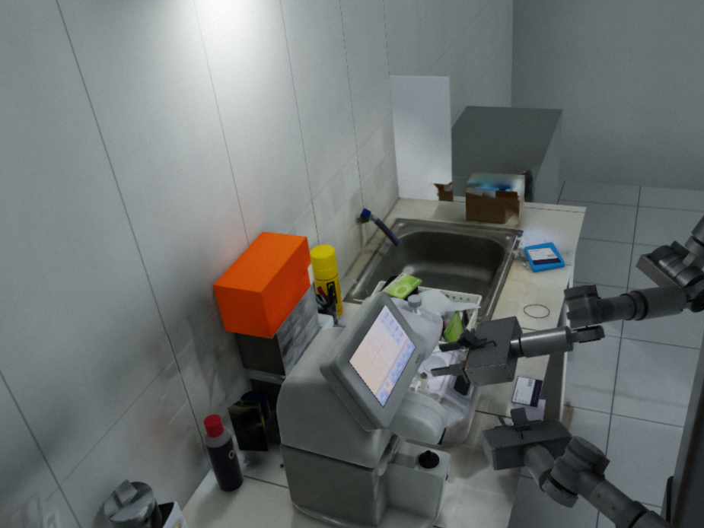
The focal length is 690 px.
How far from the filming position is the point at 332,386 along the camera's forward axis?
1058 millimetres

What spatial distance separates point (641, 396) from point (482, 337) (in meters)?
1.586

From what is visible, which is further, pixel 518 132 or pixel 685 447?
pixel 518 132

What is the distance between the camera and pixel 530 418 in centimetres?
146.3

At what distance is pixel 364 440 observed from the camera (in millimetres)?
1131

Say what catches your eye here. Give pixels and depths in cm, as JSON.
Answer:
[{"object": "brown cardboard box", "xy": [497, 194], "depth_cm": 209.3}, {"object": "large grey machine", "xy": [371, 479], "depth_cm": 118.0}, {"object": "blue packet", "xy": [542, 252], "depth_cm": 197.1}, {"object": "dark bottle", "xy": [222, 438], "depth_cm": 132.4}]

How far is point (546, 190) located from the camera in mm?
2724

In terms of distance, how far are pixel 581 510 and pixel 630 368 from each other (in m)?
0.759

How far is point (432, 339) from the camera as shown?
54.27 inches

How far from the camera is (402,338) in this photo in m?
1.164

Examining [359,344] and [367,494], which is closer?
[359,344]

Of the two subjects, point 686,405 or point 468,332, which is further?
point 686,405

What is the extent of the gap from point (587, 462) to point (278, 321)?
0.646 meters

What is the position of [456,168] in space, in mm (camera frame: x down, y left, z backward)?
(-350, -383, -2542)

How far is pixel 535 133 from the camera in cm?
272.7

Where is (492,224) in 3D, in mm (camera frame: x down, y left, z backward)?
(-124, -439, -2154)

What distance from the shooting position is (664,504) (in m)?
1.465

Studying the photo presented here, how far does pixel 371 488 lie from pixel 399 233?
1110 millimetres
